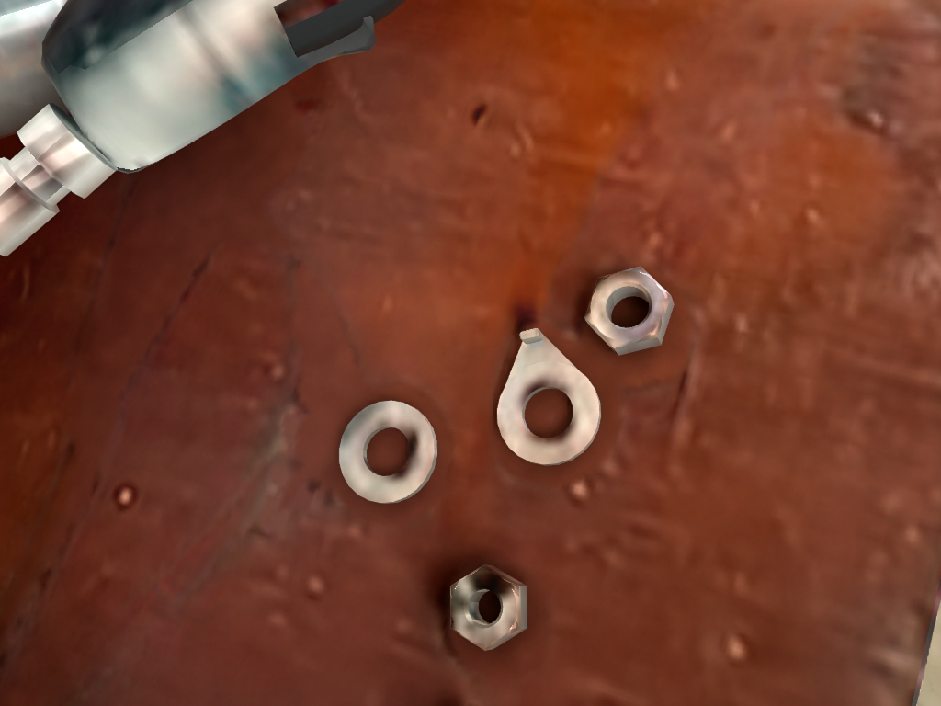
**Question:** Would you mind estimating how wide the tab washer near x=526, y=371 is in meters? Round it.
**Answer:** About 0.02m, judging by the image.

